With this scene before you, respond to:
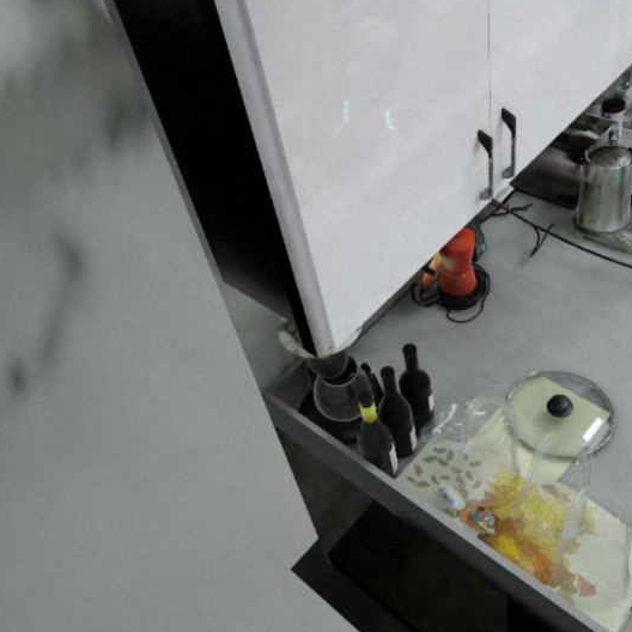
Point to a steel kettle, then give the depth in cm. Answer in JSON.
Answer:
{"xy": [615, 205], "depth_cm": 198.4}

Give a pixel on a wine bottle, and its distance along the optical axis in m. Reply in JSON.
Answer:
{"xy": [375, 437], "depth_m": 1.555}

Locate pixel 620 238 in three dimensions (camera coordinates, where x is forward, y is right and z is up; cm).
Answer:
(203.1, 87.4, 22.2)

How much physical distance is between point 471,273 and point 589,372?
0.399m

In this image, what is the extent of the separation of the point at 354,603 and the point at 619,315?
129.8 centimetres

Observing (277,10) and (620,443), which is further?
(620,443)

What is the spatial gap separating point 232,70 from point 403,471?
42.55 inches

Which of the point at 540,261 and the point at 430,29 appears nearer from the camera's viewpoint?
the point at 430,29

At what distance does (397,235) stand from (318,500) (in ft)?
3.949

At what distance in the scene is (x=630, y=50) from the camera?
1751 millimetres

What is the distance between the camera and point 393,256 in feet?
4.414

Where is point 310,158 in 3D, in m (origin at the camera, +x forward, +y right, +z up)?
(1.060, -0.008, 0.239)

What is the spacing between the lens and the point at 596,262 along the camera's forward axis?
2.021 meters

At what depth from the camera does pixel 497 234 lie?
217.8cm

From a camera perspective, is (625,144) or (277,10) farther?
(625,144)

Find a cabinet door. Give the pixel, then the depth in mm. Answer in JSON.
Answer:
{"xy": [370, 155], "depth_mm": 1163}

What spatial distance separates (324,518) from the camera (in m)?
2.347

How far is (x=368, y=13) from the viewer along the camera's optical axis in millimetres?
1020

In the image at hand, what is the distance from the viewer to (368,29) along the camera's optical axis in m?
1.033

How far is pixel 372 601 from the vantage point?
2410 millimetres
